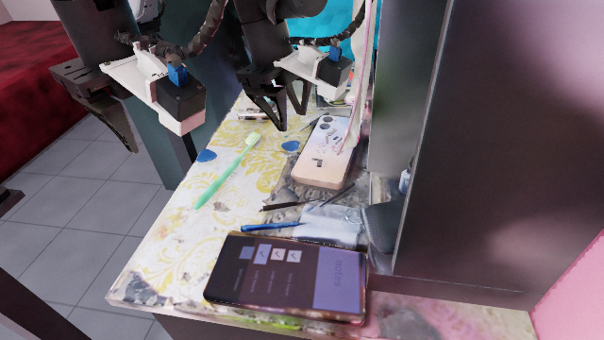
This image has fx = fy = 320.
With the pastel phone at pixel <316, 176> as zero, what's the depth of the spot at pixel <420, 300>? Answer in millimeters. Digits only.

-125

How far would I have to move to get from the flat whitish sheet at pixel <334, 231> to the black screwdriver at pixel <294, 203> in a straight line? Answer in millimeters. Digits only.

67

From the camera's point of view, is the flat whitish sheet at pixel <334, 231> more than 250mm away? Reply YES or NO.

YES

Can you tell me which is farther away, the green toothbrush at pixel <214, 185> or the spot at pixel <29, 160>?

spot at pixel <29, 160>

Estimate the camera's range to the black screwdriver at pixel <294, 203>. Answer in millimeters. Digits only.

419

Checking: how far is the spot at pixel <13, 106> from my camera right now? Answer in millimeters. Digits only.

1625

